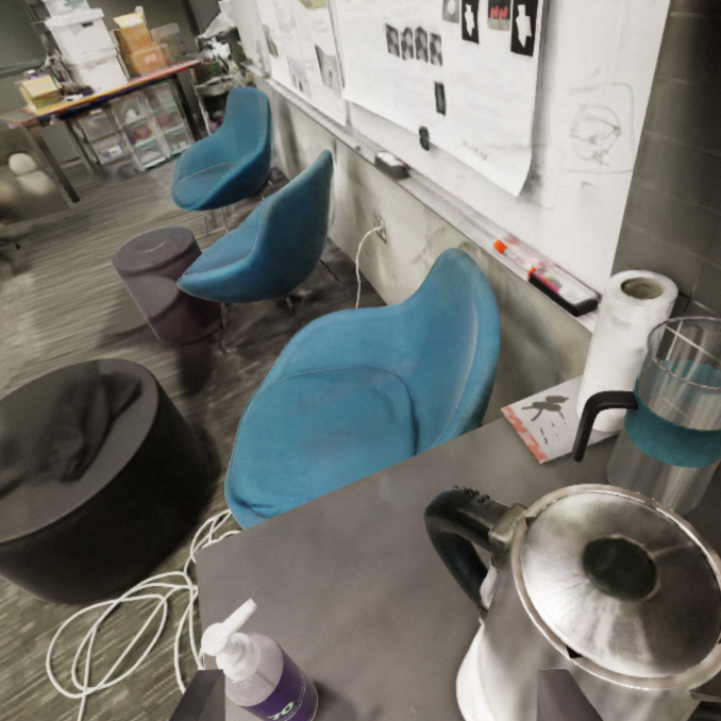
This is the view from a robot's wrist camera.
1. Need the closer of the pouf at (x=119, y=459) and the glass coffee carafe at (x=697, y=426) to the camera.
the glass coffee carafe
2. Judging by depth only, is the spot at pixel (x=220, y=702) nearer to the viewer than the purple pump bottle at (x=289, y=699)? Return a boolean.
true
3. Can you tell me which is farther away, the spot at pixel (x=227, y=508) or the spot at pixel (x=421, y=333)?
the spot at pixel (x=227, y=508)
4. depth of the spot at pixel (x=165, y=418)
around 151 cm
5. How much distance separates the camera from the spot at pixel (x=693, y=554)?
around 27 cm
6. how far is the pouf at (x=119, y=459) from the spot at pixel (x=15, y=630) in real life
around 69 cm
